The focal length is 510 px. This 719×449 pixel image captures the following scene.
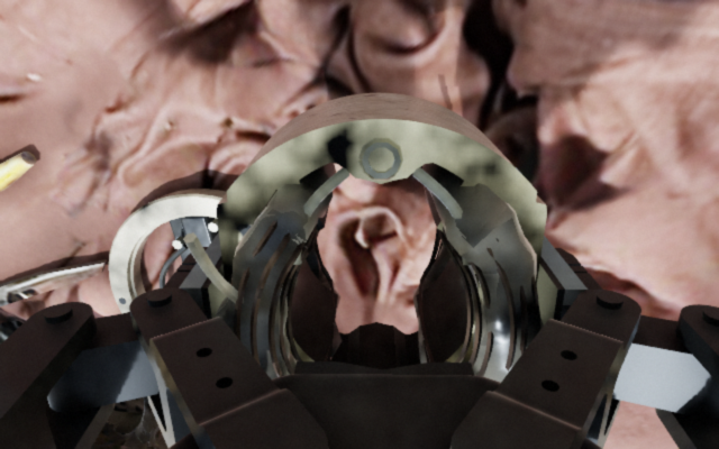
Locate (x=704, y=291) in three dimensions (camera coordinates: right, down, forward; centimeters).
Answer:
(14.8, 2.9, 21.7)

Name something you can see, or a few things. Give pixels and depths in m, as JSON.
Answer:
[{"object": "yellow rod", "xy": [16, 168], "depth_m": 0.234}]

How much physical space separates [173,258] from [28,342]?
0.162 m

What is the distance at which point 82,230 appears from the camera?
10.31 inches

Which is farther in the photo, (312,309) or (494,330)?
(312,309)

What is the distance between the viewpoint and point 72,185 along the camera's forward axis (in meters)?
0.246

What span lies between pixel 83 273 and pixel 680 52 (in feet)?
0.943

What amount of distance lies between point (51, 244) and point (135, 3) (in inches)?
5.53

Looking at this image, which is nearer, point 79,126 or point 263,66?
point 263,66

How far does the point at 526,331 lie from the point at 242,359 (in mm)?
63

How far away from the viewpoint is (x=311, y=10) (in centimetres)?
19.2

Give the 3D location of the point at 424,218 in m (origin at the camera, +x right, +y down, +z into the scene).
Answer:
(0.029, -0.003, 0.228)

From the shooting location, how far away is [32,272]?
27.6cm

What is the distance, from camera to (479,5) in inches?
7.41

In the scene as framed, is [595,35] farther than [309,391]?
Yes

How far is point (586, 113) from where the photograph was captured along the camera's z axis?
0.193 meters

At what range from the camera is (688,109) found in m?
0.190

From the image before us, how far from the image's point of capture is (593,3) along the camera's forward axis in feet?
0.589
